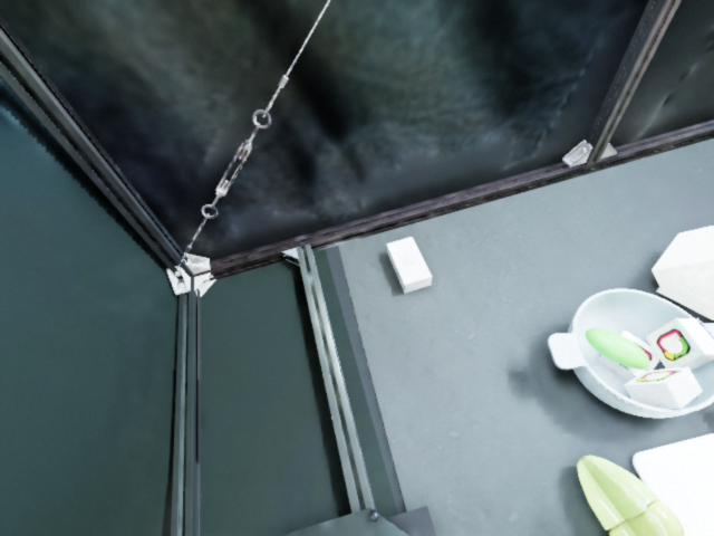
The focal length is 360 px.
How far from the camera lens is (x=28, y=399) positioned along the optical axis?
9.04 inches

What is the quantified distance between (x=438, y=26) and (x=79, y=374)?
1.408ft

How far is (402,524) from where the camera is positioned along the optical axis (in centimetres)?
29.1

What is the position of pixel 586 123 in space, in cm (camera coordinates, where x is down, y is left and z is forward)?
(-19.7, -31.3, 49.4)

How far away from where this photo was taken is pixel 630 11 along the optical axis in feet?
1.27

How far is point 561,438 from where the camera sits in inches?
13.61

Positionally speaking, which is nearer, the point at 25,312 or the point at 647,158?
the point at 25,312

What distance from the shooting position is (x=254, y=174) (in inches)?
16.60

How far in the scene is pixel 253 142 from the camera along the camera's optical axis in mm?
390

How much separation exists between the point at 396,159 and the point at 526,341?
0.27m

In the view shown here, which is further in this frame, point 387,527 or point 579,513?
point 579,513

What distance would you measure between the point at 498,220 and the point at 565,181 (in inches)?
5.07

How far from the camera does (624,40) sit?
411mm

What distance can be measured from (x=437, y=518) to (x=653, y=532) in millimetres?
158

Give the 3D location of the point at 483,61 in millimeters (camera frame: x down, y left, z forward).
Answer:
(-220, -135, 387)

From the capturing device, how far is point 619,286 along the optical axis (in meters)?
0.43

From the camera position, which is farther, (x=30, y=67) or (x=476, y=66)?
(x=476, y=66)

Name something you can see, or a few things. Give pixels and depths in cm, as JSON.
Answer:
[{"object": "green star fruit", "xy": [607, 499], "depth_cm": 29.2}, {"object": "white block", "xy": [416, 267], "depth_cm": 45.4}, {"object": "green oval toy", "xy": [629, 352], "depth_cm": 33.9}]
